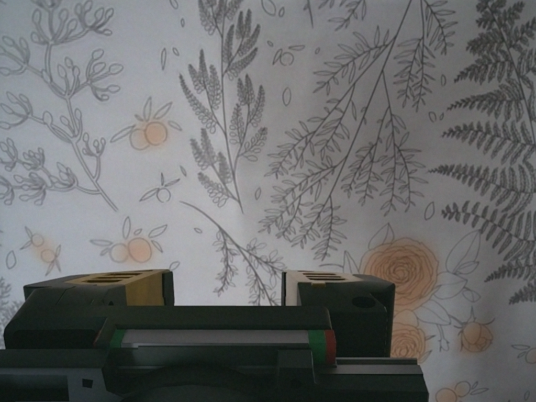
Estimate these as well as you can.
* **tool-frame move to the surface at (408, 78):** 78 mm right, 65 mm up, 78 mm forward
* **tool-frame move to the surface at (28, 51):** 88 mm left, 77 mm up, 67 mm forward
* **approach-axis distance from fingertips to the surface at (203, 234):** 71 mm
